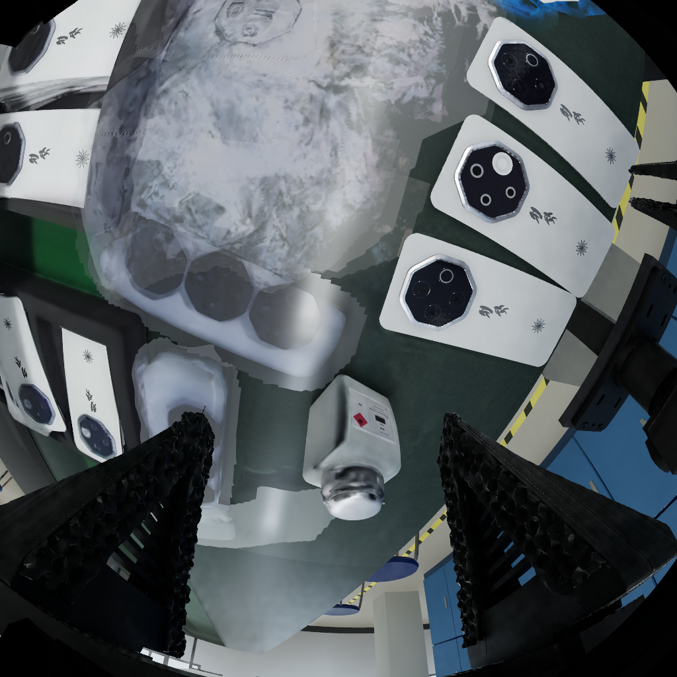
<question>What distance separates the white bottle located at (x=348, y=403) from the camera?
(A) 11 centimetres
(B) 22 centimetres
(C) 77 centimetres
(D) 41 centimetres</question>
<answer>(B) 22 centimetres</answer>
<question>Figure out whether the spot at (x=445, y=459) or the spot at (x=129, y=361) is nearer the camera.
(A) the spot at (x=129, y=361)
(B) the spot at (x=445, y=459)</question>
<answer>(B) the spot at (x=445, y=459)</answer>
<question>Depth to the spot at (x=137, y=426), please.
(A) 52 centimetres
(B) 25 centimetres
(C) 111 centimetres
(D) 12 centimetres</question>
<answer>(B) 25 centimetres</answer>
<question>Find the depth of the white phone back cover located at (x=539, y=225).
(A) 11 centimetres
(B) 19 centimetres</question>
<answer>(B) 19 centimetres</answer>
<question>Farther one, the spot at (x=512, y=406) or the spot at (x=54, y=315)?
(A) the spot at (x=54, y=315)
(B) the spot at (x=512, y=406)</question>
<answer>(B) the spot at (x=512, y=406)</answer>
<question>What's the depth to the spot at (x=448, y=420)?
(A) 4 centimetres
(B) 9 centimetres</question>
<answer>(B) 9 centimetres</answer>
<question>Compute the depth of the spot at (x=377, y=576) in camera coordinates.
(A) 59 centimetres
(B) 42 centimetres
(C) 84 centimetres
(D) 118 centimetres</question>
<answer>(D) 118 centimetres</answer>
